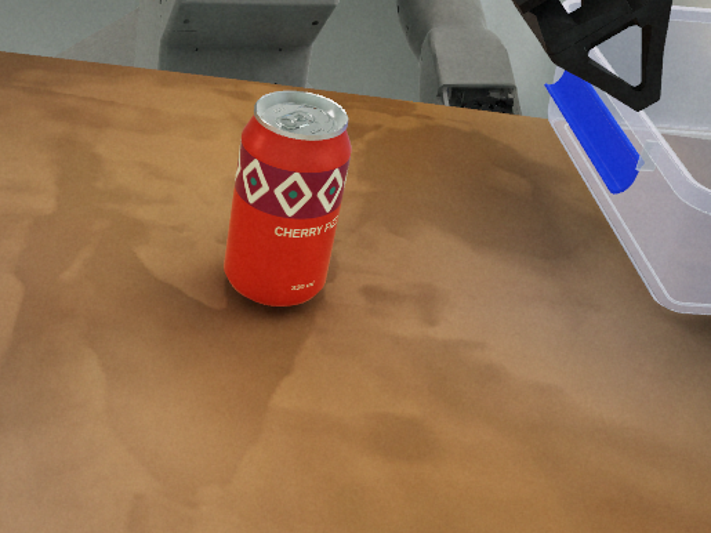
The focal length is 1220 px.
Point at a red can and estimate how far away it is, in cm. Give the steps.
Position in the image: (294, 182)
Edge pixels: (264, 305), (306, 92)
Apparent size = √((306 − 264)² + (305 − 92)²) = 217 px
Actual size ≈ 13.0 cm
Distance from the camera = focal length × actual size ÷ apparent size = 1220 × 13.0 ÷ 217 = 73.1 cm
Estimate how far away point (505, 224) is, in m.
0.858
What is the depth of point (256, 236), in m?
0.717
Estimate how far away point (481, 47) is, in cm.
142.7
